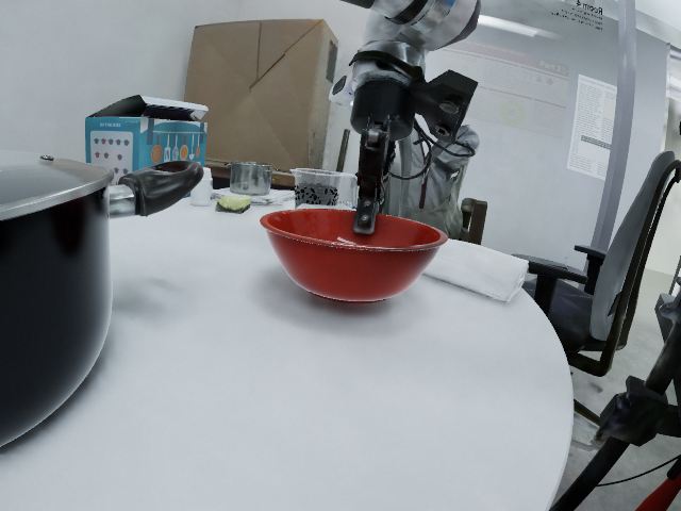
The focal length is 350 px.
Q1. How far apart are the point at 152,359 and the white towel seen at 504,280 in real space, point to point?
A1. around 372 mm

Q2. distance from the glass lid seen at 21,180 to the red bowl seen at 301,240?
A2. around 172 mm

Q3. Of the two, the white towel seen at 504,280 and the clear measuring cup seen at 334,181, which is closest to the camera?
A3. the white towel

